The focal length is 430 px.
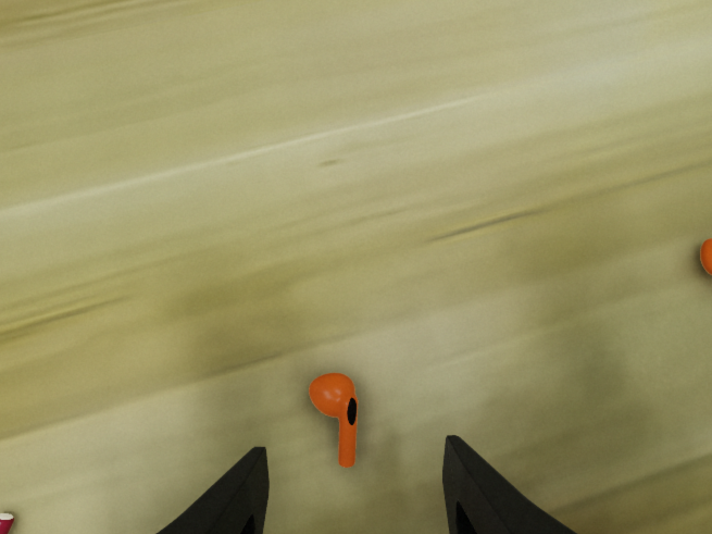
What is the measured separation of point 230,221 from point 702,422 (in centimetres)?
20.5

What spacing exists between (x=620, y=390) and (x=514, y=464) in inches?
2.04

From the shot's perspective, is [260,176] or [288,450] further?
[260,176]

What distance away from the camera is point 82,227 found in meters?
0.18

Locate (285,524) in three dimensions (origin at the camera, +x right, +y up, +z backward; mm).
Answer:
(-25, -91, -150)

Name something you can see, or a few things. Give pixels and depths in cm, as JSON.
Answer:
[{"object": "orange earbud", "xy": [326, 394], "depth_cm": 15.1}]

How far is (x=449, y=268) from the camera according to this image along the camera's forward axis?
177 millimetres

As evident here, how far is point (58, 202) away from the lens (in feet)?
0.61

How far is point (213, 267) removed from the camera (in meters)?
0.18

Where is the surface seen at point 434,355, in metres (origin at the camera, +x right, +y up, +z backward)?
(0.031, -0.035, -0.167)

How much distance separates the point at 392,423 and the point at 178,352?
8.7cm

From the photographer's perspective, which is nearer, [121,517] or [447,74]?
[121,517]

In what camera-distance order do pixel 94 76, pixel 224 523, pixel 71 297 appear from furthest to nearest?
1. pixel 94 76
2. pixel 71 297
3. pixel 224 523

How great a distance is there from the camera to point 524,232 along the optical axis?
0.18m

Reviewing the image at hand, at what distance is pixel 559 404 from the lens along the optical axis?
161 mm

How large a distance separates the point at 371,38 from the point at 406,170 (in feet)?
0.24

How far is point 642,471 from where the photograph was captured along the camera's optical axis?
6.07 inches

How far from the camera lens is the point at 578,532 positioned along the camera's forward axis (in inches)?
5.84
